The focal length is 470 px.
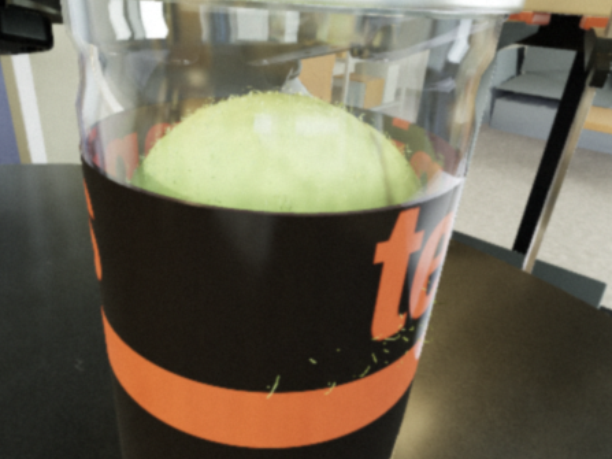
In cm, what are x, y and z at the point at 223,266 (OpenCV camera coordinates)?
(-1.2, 0.5, 6.3)

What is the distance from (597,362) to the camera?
1.093 ft

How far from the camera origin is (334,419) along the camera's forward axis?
0.081 metres

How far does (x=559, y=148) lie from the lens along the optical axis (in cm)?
145.4

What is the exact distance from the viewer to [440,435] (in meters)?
0.264

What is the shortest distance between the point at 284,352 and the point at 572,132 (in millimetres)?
409

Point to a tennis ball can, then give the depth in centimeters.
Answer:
(316, 110), 5.6 centimeters

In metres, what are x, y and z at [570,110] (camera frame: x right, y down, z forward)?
(0.753, -0.343, 1.405)

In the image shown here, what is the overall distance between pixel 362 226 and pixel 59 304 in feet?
1.082

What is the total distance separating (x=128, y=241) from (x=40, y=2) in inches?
2.39

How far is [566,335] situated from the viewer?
0.357 m

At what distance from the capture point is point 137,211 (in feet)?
0.211

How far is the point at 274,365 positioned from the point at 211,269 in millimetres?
19

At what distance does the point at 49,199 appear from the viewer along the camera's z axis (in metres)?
0.478

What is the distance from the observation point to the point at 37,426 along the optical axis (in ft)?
0.785
